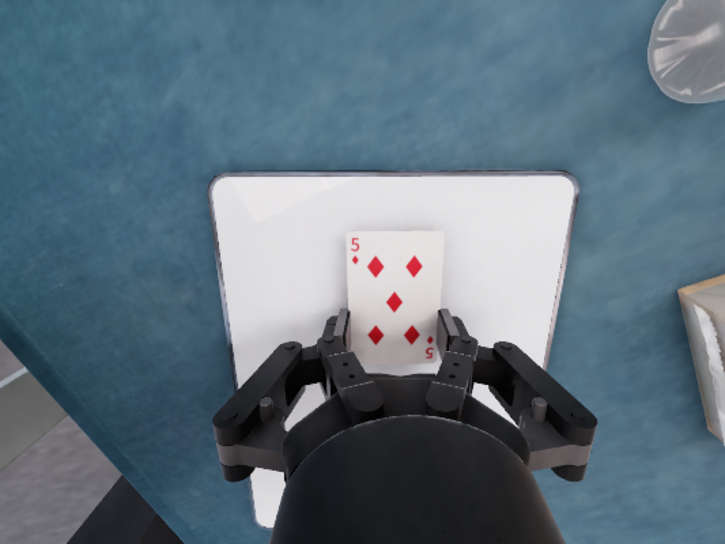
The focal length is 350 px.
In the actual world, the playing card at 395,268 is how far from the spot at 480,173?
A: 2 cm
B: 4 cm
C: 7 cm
C

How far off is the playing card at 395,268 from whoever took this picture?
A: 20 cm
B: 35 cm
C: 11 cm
A

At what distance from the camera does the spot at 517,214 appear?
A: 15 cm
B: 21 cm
B

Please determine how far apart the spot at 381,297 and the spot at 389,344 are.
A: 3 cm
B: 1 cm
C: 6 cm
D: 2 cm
A

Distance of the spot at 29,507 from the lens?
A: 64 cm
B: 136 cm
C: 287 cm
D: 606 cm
B

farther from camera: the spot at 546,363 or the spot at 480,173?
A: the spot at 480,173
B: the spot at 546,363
B

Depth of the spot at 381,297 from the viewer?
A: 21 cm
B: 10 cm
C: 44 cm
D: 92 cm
A

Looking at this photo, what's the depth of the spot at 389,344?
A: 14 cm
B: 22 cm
B

